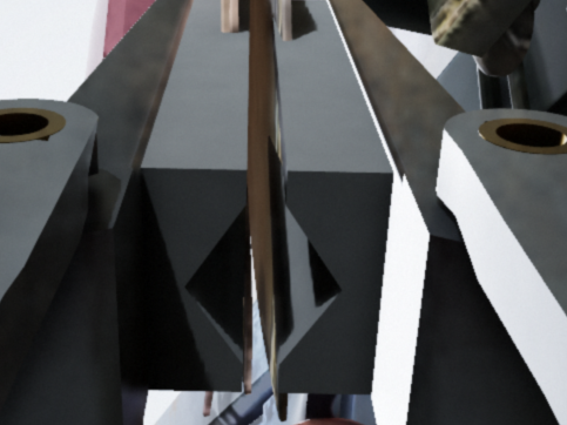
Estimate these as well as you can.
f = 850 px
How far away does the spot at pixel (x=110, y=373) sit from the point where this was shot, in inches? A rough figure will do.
Close to 2 inches.
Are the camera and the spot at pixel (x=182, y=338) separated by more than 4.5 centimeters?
yes
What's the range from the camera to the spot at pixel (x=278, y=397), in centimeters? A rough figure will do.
About 11 centimeters from the camera.
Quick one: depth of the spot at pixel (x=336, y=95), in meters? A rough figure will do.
I'd estimate 0.08 meters.
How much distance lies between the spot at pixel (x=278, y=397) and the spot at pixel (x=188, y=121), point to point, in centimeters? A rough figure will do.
Best guess: 5 centimeters.
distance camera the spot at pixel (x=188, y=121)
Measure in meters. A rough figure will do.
0.07 meters, roughly.
